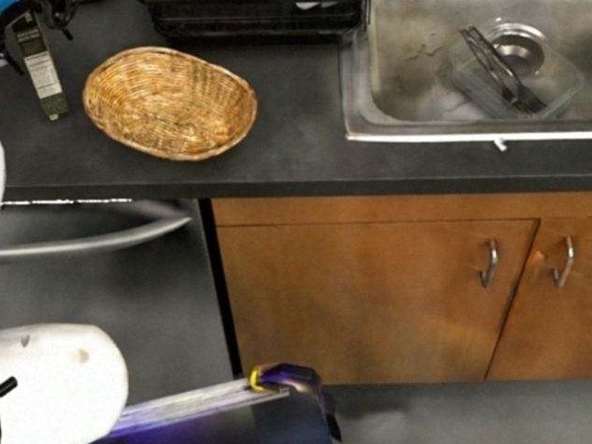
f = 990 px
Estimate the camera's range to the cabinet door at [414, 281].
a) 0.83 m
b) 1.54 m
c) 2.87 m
b
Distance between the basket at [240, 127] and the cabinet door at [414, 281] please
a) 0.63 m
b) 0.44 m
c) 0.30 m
b
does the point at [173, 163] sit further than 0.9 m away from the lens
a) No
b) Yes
b
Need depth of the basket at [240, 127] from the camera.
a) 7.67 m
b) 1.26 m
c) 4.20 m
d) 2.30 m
b
